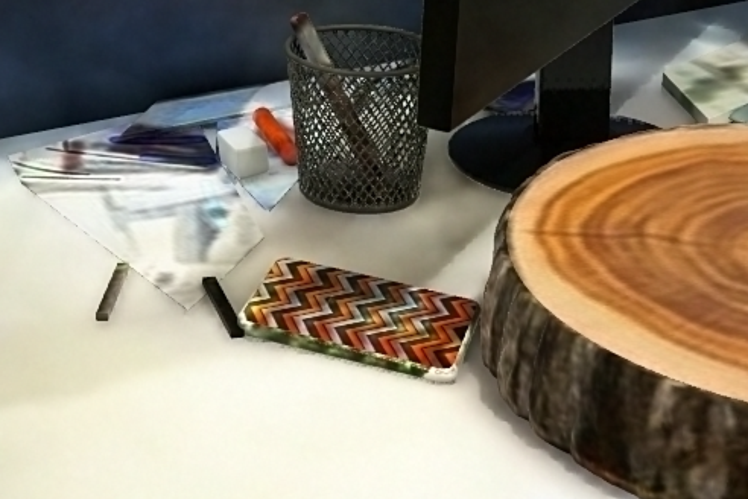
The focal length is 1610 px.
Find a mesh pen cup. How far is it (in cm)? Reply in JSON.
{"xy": [345, 177], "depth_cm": 103.6}
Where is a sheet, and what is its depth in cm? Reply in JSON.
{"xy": [113, 181], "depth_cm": 108.7}
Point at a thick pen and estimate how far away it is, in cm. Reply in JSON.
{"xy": [315, 57], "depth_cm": 104.8}
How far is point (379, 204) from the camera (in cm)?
104.5
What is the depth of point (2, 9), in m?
1.122
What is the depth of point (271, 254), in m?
0.997
